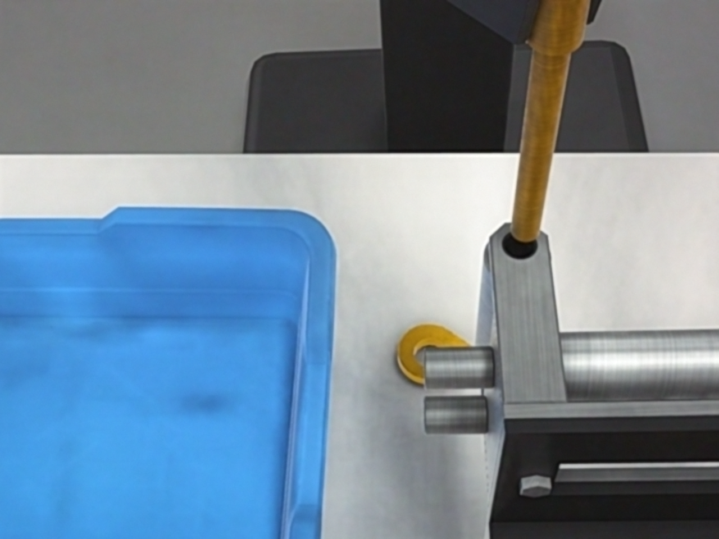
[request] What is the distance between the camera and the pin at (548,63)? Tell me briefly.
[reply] The depth is 0.249 m.
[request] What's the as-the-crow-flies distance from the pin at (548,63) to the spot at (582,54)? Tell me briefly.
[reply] Estimated: 1.196 m.
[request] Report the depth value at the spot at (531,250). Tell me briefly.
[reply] Roughly 0.338 m from the viewpoint.
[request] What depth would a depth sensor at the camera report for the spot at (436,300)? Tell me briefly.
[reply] Roughly 0.545 m from the viewpoint.
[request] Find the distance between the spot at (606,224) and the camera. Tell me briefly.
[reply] The spot at (606,224) sits about 0.566 m away.
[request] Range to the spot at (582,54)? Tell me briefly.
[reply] I'd estimate 1.384 m.
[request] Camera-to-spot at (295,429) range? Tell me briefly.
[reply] 0.445 m from the camera.
